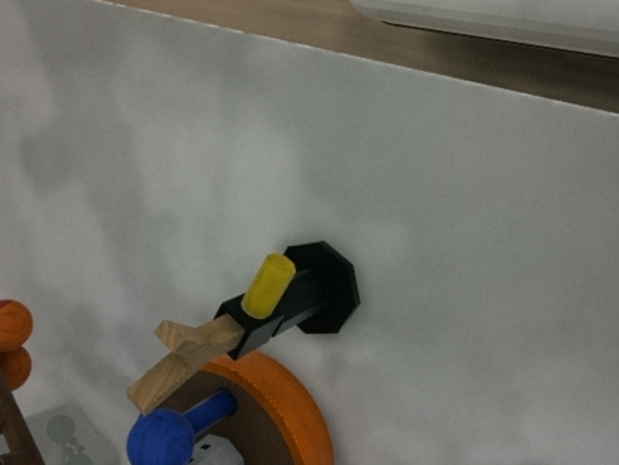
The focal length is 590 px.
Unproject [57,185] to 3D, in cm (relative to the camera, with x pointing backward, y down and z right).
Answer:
(-44.8, -3.5, -19.1)

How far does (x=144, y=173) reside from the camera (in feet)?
1.30

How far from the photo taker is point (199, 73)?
35.6 centimetres

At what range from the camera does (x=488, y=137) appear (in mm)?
273

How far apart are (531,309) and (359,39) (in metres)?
0.90

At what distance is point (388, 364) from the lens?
0.32 m

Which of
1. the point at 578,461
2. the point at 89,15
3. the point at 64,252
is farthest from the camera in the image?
the point at 64,252

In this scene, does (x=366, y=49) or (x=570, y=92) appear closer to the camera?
(x=570, y=92)

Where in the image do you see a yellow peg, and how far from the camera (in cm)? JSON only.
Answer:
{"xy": [273, 276], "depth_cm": 26.2}

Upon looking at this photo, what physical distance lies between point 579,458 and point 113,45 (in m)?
0.36

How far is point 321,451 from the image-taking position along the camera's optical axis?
34.1 cm

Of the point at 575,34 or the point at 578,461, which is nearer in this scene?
the point at 578,461

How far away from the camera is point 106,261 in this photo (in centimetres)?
43.4

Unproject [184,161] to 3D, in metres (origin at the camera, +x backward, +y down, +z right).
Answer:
(-0.375, -0.045, -0.079)

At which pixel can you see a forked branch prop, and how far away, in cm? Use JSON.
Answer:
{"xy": [154, 388], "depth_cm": 24.2}

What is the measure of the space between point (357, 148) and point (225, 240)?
0.358ft

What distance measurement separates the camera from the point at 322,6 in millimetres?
1116

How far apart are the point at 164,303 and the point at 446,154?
225 millimetres

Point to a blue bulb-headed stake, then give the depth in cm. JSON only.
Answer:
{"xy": [170, 449], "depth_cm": 28.7}

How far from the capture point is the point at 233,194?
14.14 inches
